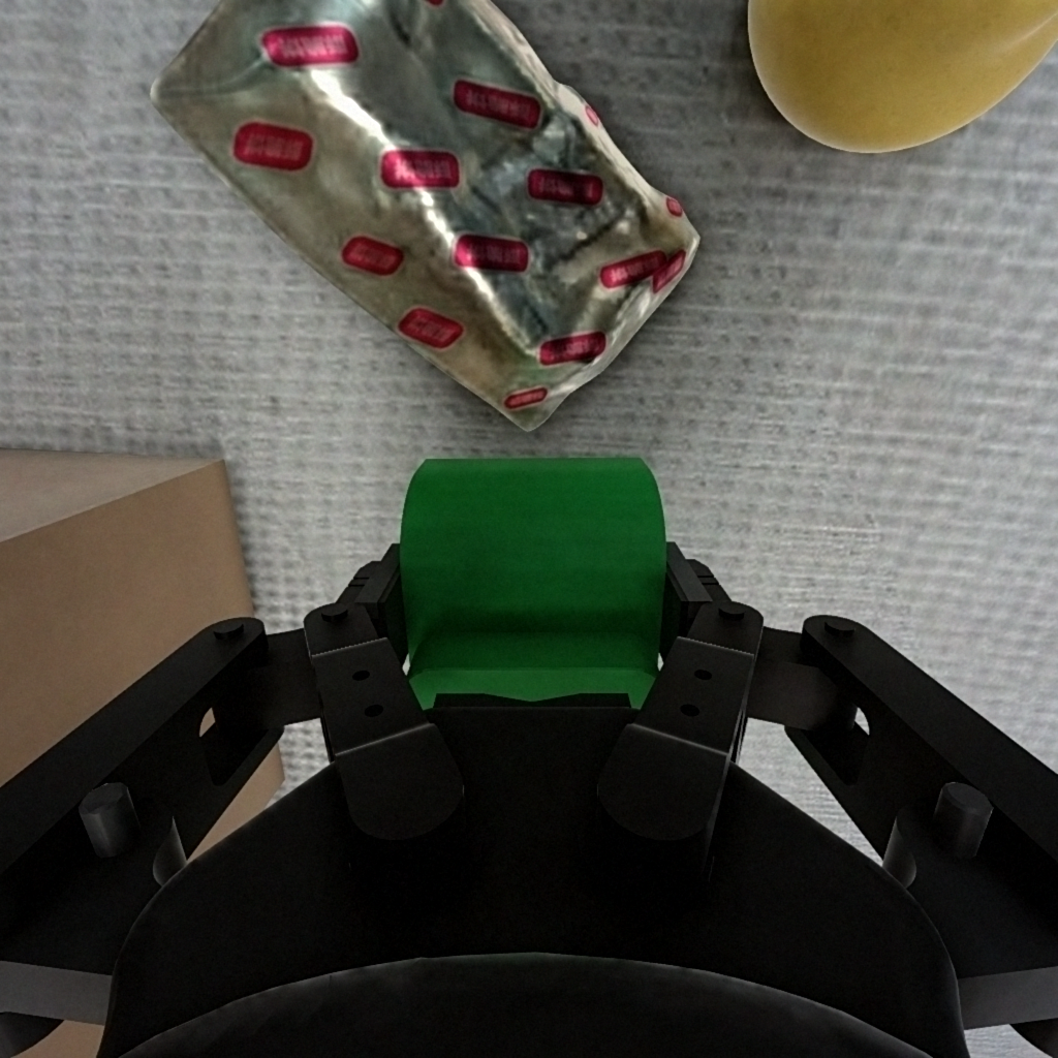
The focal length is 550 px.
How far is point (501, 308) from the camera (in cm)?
17.2
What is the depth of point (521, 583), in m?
0.131
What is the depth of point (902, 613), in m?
0.242
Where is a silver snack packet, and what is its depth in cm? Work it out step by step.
Position in the image: (323, 127)
Edges: (320, 275), (538, 58)
Size in pixels = sqrt((538 - 320)^2 + (275 - 58)^2) = 308 px
Actual size: about 8.9 cm
Distance = focal length * actual size / size in pixels = 550 * 8.9 / 308 = 15.9 cm
